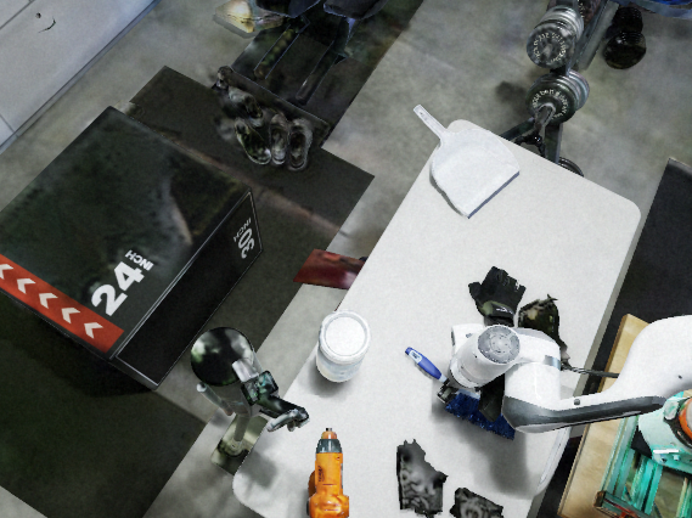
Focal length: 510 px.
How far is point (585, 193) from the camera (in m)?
1.453
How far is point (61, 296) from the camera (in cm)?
161.0
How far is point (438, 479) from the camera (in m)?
1.121
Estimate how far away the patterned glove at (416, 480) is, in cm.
112.4
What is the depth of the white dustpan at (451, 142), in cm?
144.8
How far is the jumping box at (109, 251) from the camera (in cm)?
174.3
